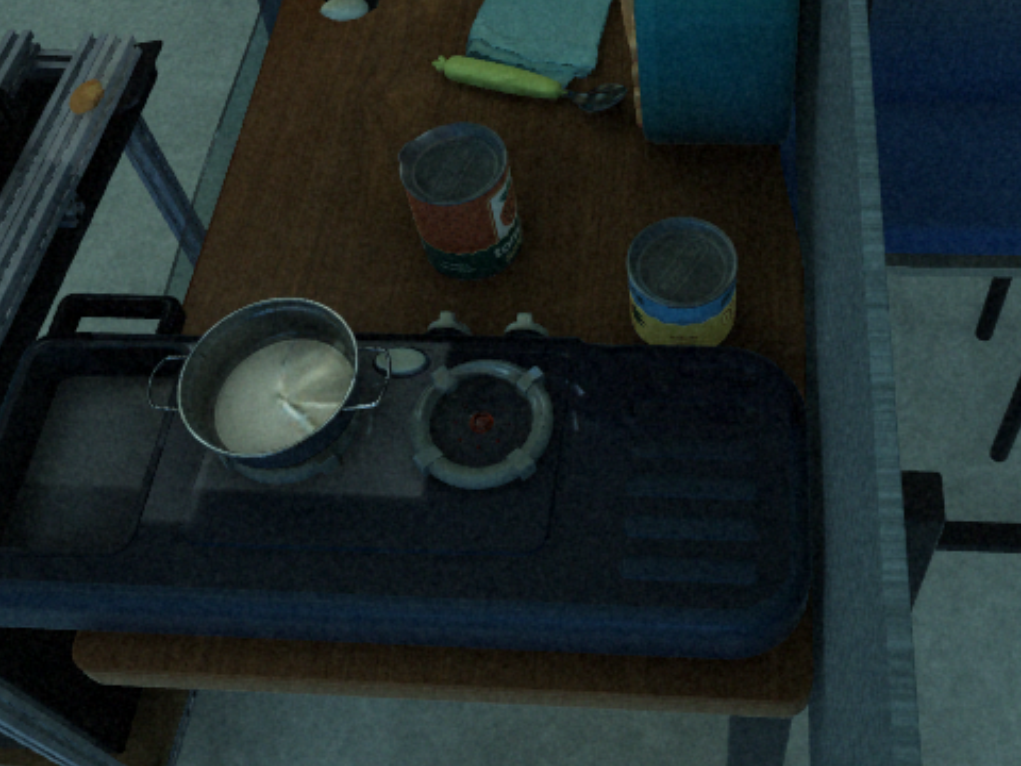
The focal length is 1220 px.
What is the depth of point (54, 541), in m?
0.693
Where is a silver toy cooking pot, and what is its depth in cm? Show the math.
Pixel: (279, 371)
Edge pixels: (198, 442), (344, 321)
Size in pixels = sqrt((344 - 198)**2 + (442 - 321)**2) = 190 px
Actual size ~ 10.0 cm
Distance = focal length * actual size / size in pixels = 1220 * 10.0 / 190 = 64.2 cm
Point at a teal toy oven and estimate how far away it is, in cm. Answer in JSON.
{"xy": [728, 1], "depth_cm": 73.1}
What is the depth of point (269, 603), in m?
0.633
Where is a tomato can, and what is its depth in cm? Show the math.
Pixel: (460, 247)
Edge pixels: (445, 123), (476, 280)
Size in pixels = sqrt((476 - 445)**2 + (280 - 123)**2) = 160 px
Actual size ~ 10.4 cm
Distance = focal length * actual size / size in pixels = 1220 * 10.4 / 160 = 79.3 cm
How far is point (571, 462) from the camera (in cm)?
66.7
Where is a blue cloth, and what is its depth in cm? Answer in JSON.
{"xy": [520, 15], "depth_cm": 93.1}
